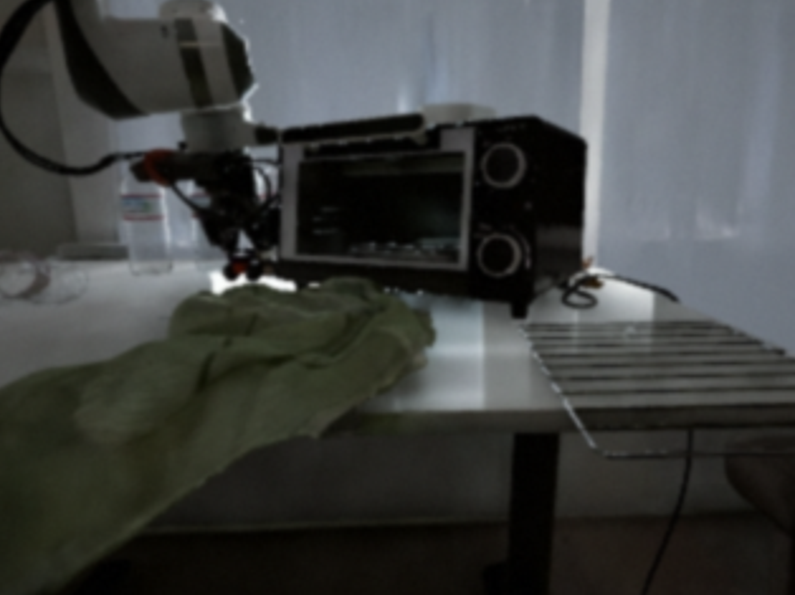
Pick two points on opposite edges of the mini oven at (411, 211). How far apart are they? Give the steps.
Physical size ≈ 40.1 cm
Edges: (276, 207), (584, 218)
Size in pixels = √((584 − 276)² + (218 − 207)²) = 308 px
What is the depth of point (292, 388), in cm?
28.0
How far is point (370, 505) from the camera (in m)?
1.296
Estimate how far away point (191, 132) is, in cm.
61.8
